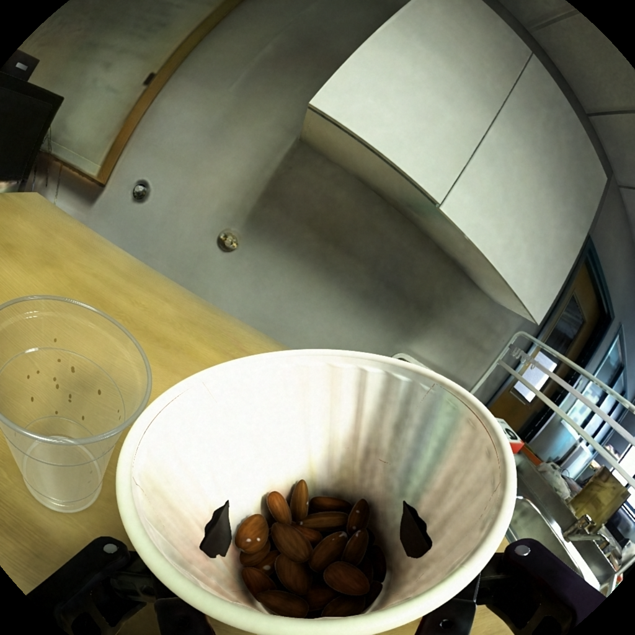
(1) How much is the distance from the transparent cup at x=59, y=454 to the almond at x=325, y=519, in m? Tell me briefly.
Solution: 0.120 meters
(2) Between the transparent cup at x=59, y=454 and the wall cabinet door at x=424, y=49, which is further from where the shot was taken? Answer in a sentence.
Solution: I think the wall cabinet door.
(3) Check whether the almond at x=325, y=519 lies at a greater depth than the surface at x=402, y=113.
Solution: No.
